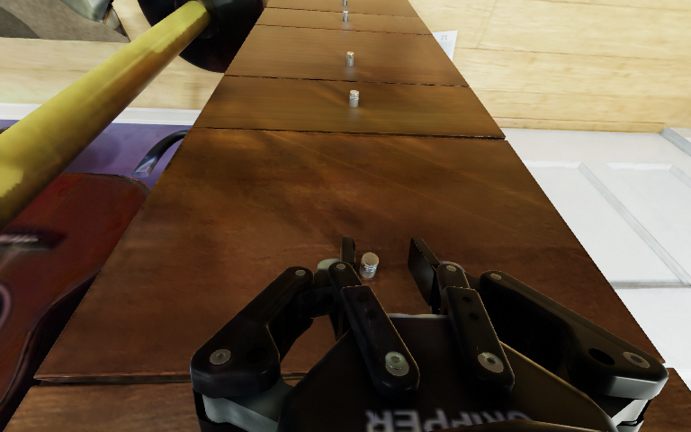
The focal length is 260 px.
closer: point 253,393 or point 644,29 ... Point 253,393
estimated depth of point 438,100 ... 34 centimeters
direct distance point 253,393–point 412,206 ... 18 centimeters
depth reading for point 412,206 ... 22 centimeters
